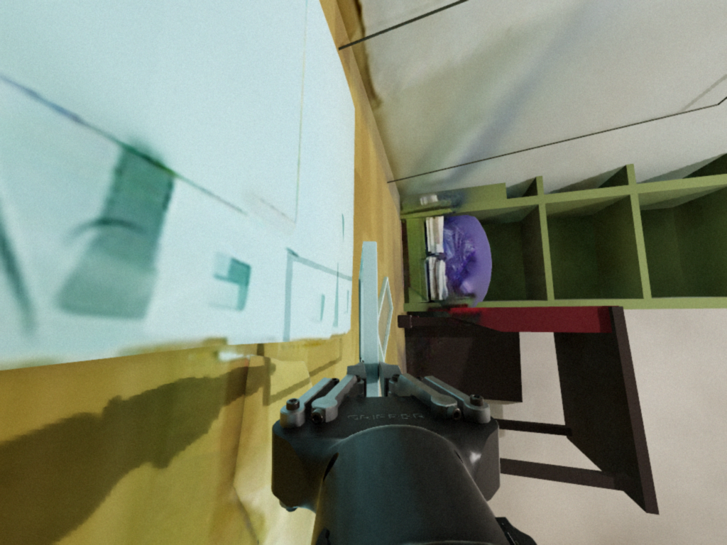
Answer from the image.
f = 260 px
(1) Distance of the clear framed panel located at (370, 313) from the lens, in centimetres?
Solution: Roughly 21.4 centimetres from the viewpoint.
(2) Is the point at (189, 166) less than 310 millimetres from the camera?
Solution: yes
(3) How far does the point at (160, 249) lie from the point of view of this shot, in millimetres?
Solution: 134 millimetres from the camera.
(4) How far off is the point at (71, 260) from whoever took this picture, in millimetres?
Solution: I'd estimate 101 millimetres.
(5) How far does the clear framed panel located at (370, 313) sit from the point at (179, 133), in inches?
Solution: Roughly 6.7 inches.
